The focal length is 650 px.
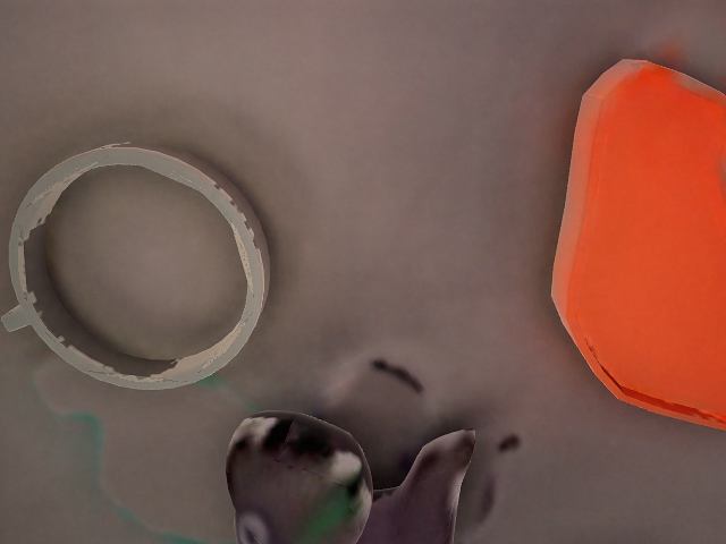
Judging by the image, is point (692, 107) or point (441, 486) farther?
point (441, 486)

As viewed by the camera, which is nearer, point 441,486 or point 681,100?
point 681,100

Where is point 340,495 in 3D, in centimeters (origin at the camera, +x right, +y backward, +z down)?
(-0.3, -10.1, 3.5)

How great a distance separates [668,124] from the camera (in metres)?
0.094

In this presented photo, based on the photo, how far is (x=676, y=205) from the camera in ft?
0.322

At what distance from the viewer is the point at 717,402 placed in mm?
109

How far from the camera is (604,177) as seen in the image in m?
0.097

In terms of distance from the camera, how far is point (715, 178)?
0.316 ft

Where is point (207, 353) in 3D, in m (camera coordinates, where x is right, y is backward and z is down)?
(-0.028, -0.116, 0.014)

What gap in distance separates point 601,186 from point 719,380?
0.130 ft

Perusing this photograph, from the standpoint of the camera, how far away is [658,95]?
0.093m

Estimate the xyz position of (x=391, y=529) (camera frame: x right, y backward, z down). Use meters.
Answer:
(0.005, -0.114, 0.045)

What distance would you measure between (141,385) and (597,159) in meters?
0.082

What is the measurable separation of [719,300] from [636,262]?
0.049 feet

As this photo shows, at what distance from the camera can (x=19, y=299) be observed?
108 millimetres

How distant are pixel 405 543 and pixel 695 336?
0.195 ft

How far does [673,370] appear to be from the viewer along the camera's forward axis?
0.108 meters

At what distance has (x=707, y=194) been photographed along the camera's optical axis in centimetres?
9.7

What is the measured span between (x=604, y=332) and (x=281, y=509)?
5.8 centimetres
